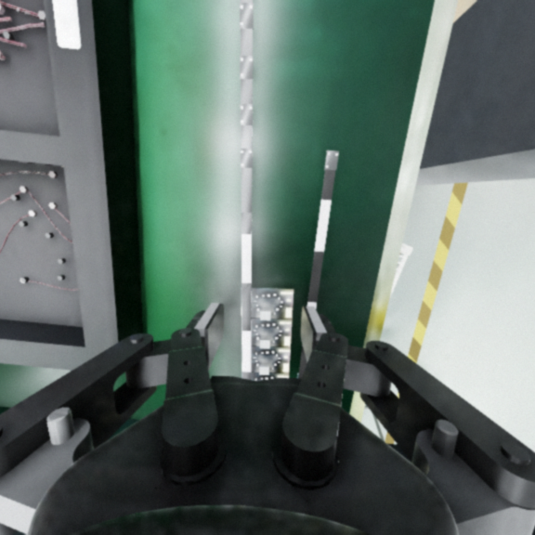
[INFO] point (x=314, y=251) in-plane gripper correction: 3.3 cm to the right, 4.0 cm up
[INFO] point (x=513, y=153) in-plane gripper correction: 18.2 cm to the right, 10.7 cm up
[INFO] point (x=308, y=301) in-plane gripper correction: 3.1 cm to the right, 0.5 cm up
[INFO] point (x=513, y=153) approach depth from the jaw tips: 5.8 cm
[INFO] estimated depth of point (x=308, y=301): 17.2 cm
